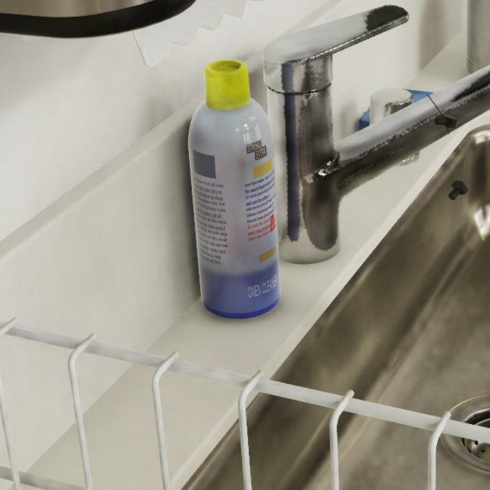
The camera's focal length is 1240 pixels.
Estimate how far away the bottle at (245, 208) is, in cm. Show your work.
Real size: about 6.2 cm
Edge pixels: (194, 211), (275, 207)
Size in pixels = sqrt((275 - 194)^2 + (211 - 207)^2) = 81 px
Distance from the camera = focal length * real size / size in pixels = 1240 * 6.2 / 81 = 94.9 cm
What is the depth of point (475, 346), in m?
1.19
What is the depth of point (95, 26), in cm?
48.6
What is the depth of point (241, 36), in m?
1.03
